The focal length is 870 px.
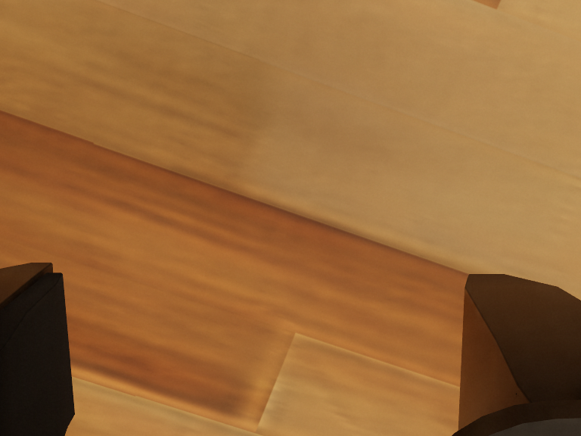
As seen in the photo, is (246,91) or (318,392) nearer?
(246,91)

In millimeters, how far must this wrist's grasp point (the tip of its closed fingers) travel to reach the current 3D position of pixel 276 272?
97

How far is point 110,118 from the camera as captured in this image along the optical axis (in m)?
0.201

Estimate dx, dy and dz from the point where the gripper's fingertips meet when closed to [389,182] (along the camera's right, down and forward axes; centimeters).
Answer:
(2.6, -2.4, 8.8)

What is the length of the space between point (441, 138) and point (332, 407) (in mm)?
76

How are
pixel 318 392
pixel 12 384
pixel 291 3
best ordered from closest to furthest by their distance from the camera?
1. pixel 12 384
2. pixel 291 3
3. pixel 318 392

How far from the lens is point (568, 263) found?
8.26 inches

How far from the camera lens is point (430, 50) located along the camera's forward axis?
19.3 cm

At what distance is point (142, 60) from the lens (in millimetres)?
196

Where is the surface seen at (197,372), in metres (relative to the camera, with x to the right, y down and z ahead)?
(-0.024, 0.039, 0.223)

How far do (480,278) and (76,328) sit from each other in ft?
0.445

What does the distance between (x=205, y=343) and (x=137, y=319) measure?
1.8 cm

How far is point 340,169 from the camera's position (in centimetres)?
20.3

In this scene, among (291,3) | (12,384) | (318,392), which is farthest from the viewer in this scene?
(318,392)

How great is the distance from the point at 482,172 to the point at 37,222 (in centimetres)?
10.6

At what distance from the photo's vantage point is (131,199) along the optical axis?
0.681 ft

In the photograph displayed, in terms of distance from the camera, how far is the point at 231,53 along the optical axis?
195 mm

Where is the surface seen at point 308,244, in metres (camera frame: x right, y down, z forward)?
(0.004, 0.006, 0.210)

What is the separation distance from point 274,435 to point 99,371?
4.8cm

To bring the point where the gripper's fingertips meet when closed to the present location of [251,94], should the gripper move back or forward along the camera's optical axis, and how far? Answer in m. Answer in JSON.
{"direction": "forward", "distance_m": 0.082}

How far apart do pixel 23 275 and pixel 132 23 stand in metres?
0.099

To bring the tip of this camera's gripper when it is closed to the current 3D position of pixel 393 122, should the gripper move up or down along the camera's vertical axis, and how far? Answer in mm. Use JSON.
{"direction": "up", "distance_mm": 38}

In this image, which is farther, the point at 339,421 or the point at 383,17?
the point at 339,421

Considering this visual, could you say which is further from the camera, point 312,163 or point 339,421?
point 339,421

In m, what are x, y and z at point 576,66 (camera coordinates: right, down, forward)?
(0.064, -0.034, 0.193)

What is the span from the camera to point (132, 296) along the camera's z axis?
216 millimetres

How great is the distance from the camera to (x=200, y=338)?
22.0 cm
